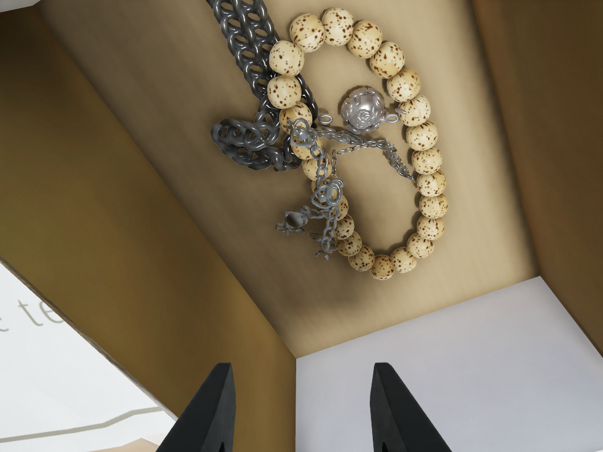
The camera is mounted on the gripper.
Camera-to-speckled bead bracelet seen at (285, 90) range?
[A] 82 millimeters
[B] 55 millimeters
[C] 121 millimeters
[D] 37 millimeters
-> C
how much farther is the spot at pixel (598, 446) compared to the spot at pixel (19, 266)
[A] 155 millimeters
[B] 77 millimeters
[C] 39 millimeters
[D] 311 millimeters
-> C
Please estimate how far the speckled bead bracelet seen at (285, 90) lies from the chunky chain bracelet seen at (247, 23). (in mm)
-> 22 millimeters.
Distance between the spot at pixel (581, 424) and the spot at pixel (598, 446) please
(in mm)
-> 7 millimeters.
What is the distance between the camera and the spot at pixel (428, 252)?
[A] 161 millimeters
[B] 329 millimeters
-> A
Say which is nearer to the lens: the thin silver chain bracelet seen at (304, 133) or the spot at pixel (46, 269).
[A] the spot at pixel (46, 269)
[B] the thin silver chain bracelet seen at (304, 133)
-> A
